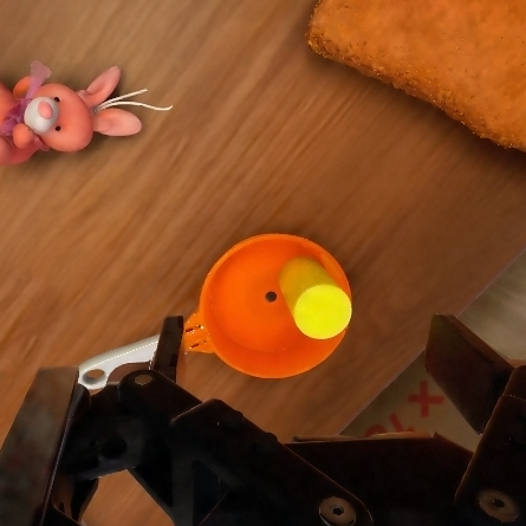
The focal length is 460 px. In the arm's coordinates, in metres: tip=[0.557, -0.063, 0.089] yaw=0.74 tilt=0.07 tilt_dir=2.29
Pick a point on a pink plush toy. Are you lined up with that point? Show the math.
Pink plush toy: pixel (26, 127)
Going straight down, the gripper lands at: (268, 251)
Gap right in the picture ≈ -0.125 m
Gap up in the picture ≈ 0.072 m
Picture right, in the arm's axes = (cos(yaw), sin(yaw)) = (cos(0.74), sin(0.74)) = (0.738, 0.674)
Picture up, in the arm's axes = (-sin(yaw), cos(yaw)) = (-0.674, 0.738)
Move = gap right × picture right + gap up × picture up = -0.125 × (0.738, 0.674) + 0.072 × (-0.674, 0.738) = (-0.141, -0.031) m
Target = tip + move = (0.557, -0.063) + (-0.141, -0.031) = (0.416, -0.094) m
Length of the move = √((-0.141)² + (-0.031)²) = 0.144 m
Lined up (within 0.02 m)? 0.144 ≥ 0.02, so no
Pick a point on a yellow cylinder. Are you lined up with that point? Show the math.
Yellow cylinder: pixel (307, 283)
Going straight down, the gripper lands at: (268, 251)
Gap right in the picture ≈ 0.015 m
Gap up in the picture ≈ -0.004 m
Picture right, in the arm's axes = (cos(yaw), sin(yaw)) = (cos(0.74), sin(0.74)) = (0.738, 0.674)
Picture up, in the arm's axes = (-sin(yaw), cos(yaw)) = (-0.674, 0.738)
Move = gap right × picture right + gap up × picture up = 0.015 × (0.738, 0.674) + (-0.004) × (-0.674, 0.738) = (0.014, 0.007) m
Target = tip + move = (0.557, -0.063) + (0.014, 0.007) = (0.571, -0.056) m
Length of the move = √(0.014² + 0.007²) = 0.016 m
Lined up (within 0.02 m)? 0.016 < 0.02, so yes
